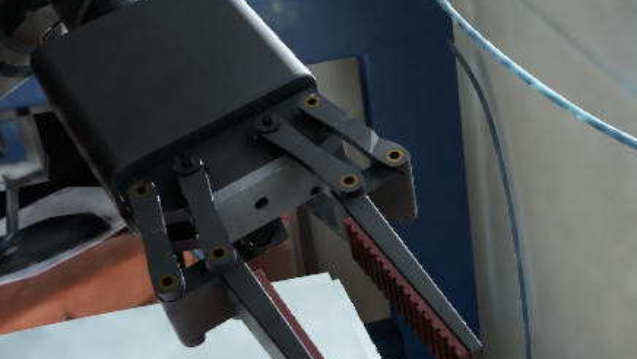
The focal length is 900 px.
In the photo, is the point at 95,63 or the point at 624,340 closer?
the point at 95,63

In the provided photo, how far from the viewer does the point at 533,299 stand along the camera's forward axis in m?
1.38

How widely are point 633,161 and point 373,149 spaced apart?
75.5cm

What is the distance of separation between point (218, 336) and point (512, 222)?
0.62 meters

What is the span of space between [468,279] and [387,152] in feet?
3.98

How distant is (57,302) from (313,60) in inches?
19.58

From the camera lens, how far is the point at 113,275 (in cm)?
127.3

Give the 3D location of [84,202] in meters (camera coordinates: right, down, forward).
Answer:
(-0.393, 0.038, 1.523)

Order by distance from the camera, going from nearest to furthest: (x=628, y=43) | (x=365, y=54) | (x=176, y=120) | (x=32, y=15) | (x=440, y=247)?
(x=176, y=120), (x=32, y=15), (x=628, y=43), (x=365, y=54), (x=440, y=247)

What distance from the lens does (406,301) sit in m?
0.29

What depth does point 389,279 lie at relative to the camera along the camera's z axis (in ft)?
0.99

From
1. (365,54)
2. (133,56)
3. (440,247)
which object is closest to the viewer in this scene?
(133,56)

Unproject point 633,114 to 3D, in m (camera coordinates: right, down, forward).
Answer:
(0.349, -0.072, 0.985)

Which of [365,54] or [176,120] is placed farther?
[365,54]

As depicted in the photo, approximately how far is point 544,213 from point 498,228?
19.2 cm

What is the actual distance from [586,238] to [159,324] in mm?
569

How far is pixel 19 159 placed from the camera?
135.3cm

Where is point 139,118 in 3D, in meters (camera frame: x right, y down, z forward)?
(-0.070, -0.024, 0.356)

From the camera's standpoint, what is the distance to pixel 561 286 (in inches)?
49.85

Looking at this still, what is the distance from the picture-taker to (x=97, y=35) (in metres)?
0.40

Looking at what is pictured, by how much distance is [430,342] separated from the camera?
29.2cm

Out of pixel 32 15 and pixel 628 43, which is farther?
pixel 628 43

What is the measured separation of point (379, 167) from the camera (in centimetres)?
32.8
